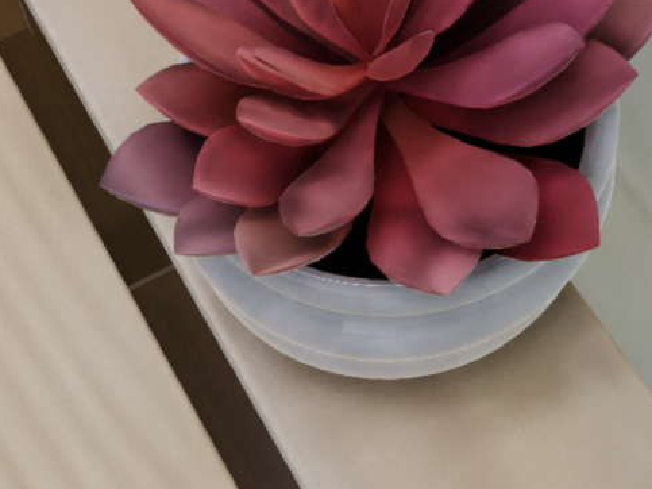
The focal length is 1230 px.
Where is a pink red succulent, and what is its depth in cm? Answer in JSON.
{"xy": [409, 224], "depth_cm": 15.1}
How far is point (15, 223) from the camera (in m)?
0.27
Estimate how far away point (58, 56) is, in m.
0.23
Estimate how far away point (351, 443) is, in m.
0.19
